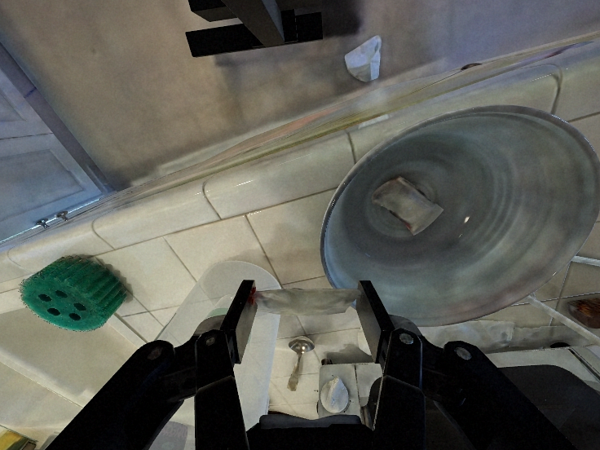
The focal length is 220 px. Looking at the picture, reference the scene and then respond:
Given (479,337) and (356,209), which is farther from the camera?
(479,337)

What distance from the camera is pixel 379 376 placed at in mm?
305

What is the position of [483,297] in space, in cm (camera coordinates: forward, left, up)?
(18.2, -15.9, -6.3)

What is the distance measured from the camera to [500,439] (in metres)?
0.061

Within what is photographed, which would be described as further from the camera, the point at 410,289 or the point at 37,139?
the point at 37,139

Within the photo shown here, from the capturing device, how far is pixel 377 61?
33.59 inches

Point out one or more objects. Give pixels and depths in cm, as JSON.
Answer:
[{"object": "silver wrapper", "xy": [281, 299], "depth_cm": 12.8}, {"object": "tissue", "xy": [368, 55], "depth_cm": 84.9}, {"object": "green scrubber", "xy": [95, 295], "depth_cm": 28.0}]

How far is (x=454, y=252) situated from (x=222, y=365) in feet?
0.762

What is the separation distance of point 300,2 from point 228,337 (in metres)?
0.968

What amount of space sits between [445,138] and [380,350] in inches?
6.60

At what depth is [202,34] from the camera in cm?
82.3

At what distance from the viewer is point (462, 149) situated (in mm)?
177

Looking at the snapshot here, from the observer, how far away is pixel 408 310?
0.199 m

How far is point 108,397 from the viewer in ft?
0.218

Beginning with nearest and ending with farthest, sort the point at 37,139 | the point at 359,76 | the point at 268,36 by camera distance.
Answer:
the point at 268,36 < the point at 359,76 < the point at 37,139

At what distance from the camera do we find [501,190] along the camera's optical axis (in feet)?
0.585

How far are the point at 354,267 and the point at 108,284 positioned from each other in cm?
32.5

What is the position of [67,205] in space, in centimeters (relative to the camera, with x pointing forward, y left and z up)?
(101.1, 106.0, 8.9)
